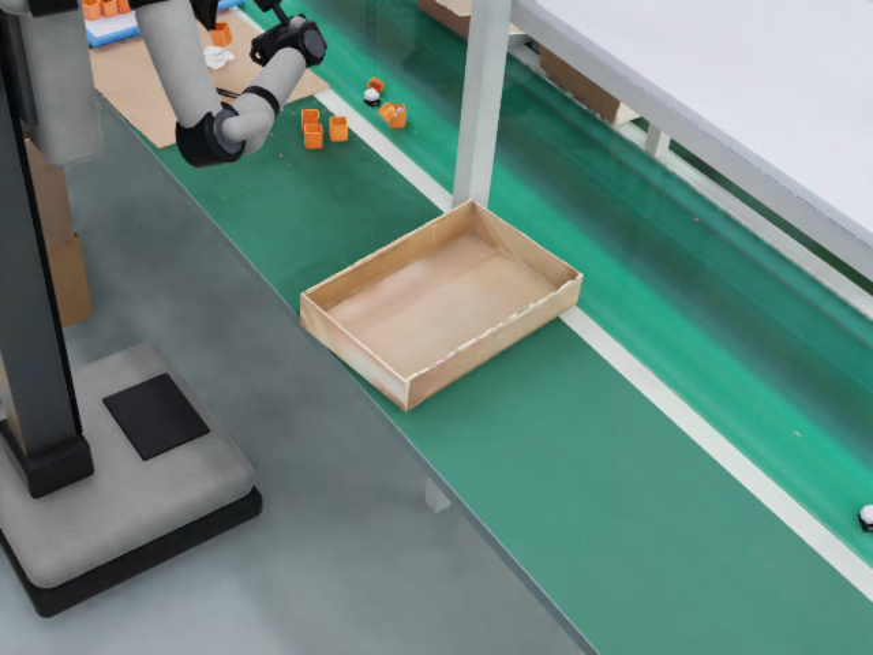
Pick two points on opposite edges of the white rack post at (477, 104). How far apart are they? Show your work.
Real span ~ 6.1 cm
Edge pixels: (462, 103), (500, 106)
Span in pixels = sqrt((500 - 462)**2 + (106 - 103)**2) = 38 px
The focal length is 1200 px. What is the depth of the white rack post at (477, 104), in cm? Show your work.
Distance = focal length * real span / span in pixels = 1200 * 6.1 / 38 = 192.6 cm
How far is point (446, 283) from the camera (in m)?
1.958
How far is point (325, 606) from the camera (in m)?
2.404
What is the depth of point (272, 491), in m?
2.609
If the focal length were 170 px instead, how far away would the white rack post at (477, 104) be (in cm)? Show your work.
Distance = focal length * real span / span in pixels = 170 * 6.1 / 38 = 27.3 cm
